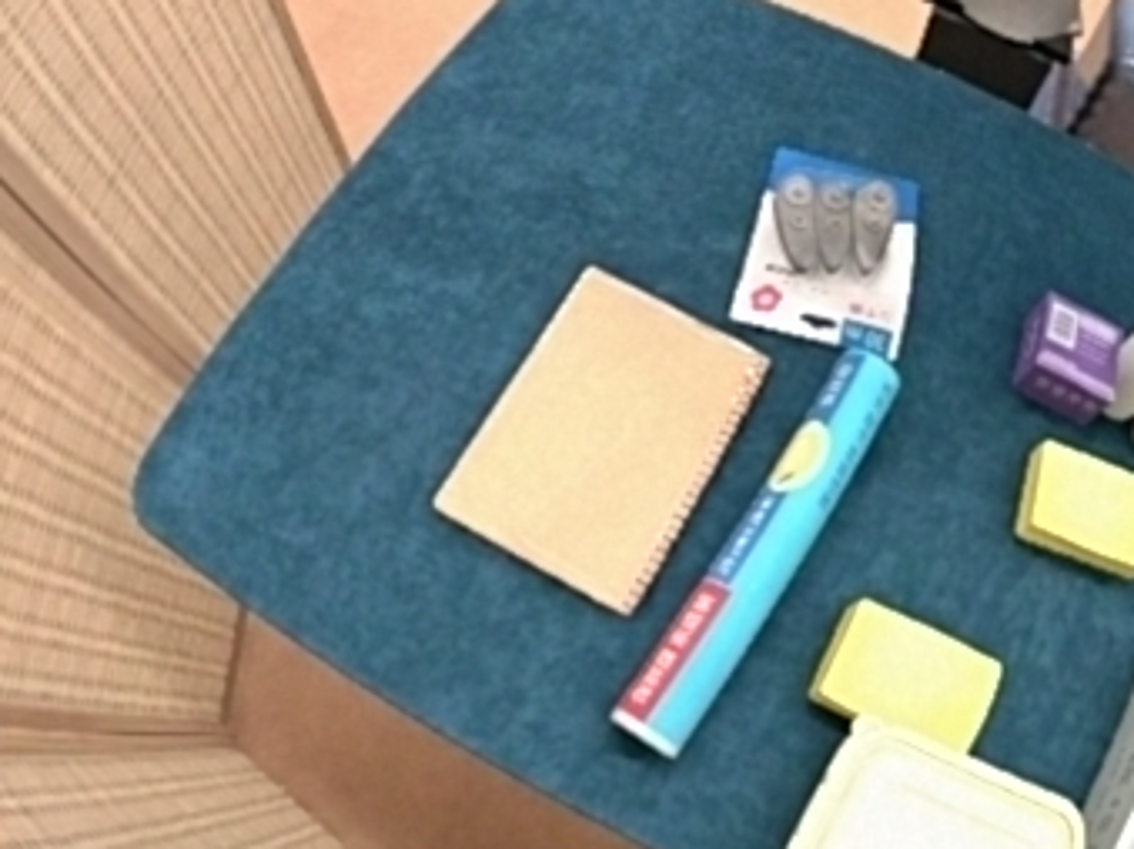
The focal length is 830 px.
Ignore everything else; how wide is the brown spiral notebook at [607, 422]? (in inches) About 6.1 inches
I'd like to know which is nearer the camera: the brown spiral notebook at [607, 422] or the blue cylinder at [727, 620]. The blue cylinder
